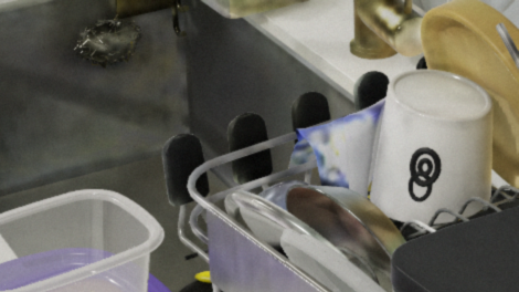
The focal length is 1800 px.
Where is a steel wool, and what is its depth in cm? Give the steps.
Pixel: (109, 32)
Endpoints: (106, 19), (111, 63)
Size in pixels = sqrt((111 - 106)^2 + (63 - 19)^2) = 44 px
True size ≈ 5.1 cm
Depth = focal length * true size / size in pixels = 1800 * 5.1 / 44 = 208.6 cm
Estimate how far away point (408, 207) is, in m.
1.363
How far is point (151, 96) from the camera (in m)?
2.138
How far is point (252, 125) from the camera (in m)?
1.385
